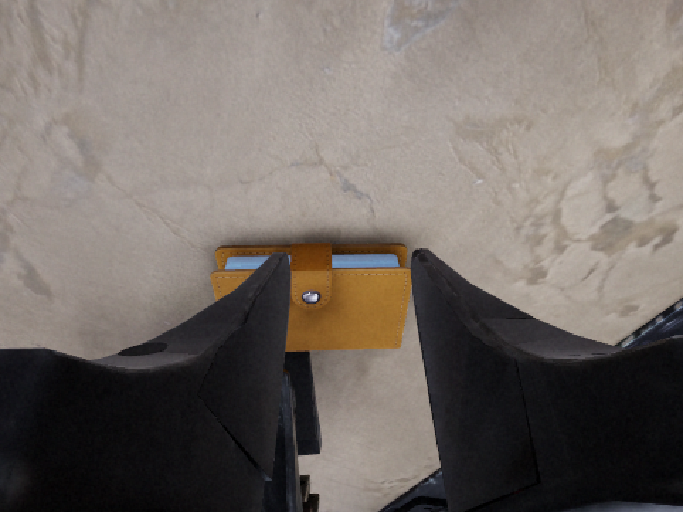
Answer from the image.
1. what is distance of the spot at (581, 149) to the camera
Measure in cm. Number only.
21.1
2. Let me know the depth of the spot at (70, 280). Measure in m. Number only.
0.255
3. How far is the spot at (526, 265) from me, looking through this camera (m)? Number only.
0.262
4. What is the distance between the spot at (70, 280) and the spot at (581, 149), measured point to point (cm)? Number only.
28.0
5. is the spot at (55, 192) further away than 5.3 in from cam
Yes
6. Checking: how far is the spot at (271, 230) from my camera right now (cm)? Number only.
23.6
